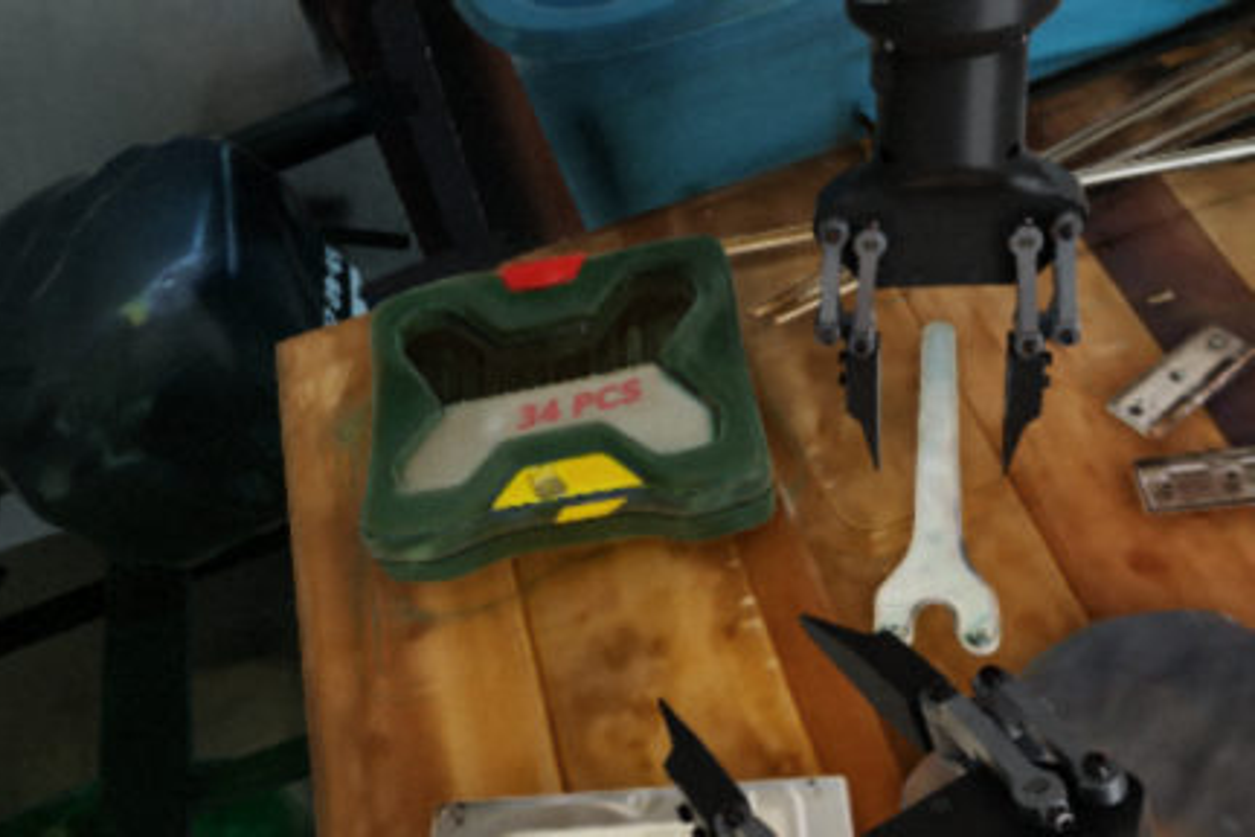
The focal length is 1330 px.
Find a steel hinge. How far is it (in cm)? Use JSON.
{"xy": [1215, 353], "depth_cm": 55.9}
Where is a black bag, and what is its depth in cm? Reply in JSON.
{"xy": [169, 408], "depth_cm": 102.7}
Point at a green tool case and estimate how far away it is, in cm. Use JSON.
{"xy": [582, 417], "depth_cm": 57.9}
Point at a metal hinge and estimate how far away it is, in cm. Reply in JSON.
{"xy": [1212, 483], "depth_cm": 51.5}
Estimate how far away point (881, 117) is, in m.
0.455
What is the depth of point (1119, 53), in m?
0.676
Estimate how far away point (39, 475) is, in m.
1.054
